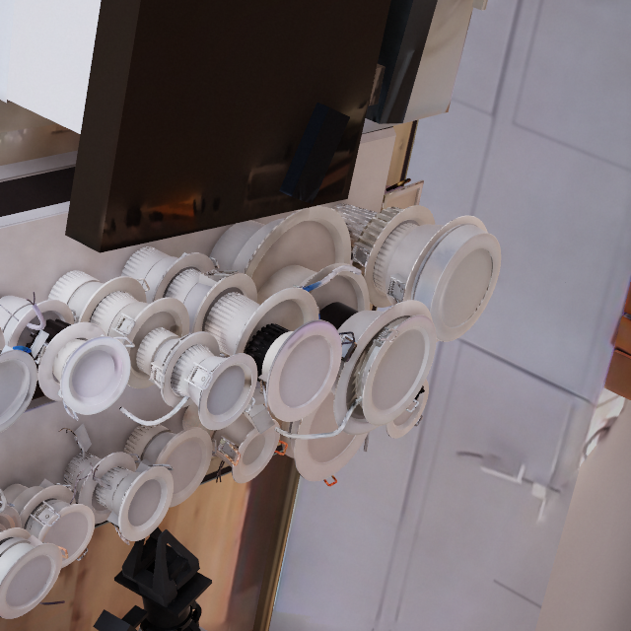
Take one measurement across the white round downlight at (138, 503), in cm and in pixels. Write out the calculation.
True size ~ 8.2 cm
Endpoints: (101, 505), (170, 502)
Size in the image = sqrt((170 - 101)**2 + (505 - 502)**2) = 69 px
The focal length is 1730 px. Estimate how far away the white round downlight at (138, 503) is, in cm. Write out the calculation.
Depth = focal length * true size / size in the image = 1730 * 8.2 / 69 = 205.6 cm
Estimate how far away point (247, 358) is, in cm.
181.7
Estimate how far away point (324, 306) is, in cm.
207.2
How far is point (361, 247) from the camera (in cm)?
221.0
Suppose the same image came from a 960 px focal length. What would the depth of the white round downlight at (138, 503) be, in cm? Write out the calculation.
Depth = focal length * true size / size in the image = 960 * 8.2 / 69 = 114.1 cm
